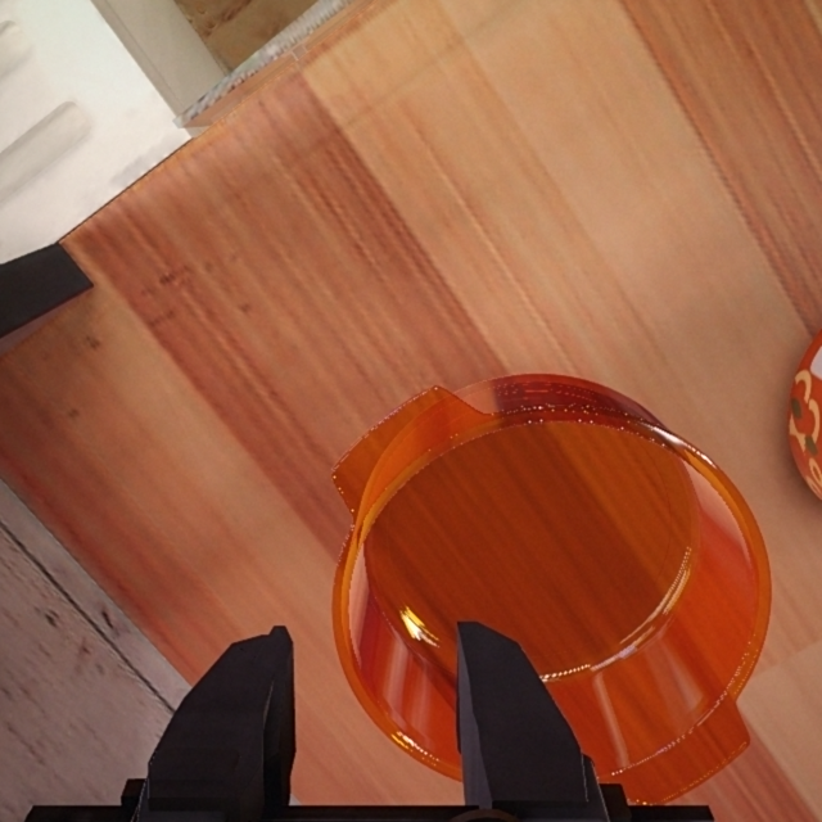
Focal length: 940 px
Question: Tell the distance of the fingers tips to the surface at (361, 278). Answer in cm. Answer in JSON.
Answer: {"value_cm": 8.5}

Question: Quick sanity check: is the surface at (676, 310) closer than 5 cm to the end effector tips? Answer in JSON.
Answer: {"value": false}

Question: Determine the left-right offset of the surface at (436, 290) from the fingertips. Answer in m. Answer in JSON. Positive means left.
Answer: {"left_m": -0.011}

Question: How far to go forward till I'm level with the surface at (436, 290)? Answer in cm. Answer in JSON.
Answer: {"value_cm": 5.2}

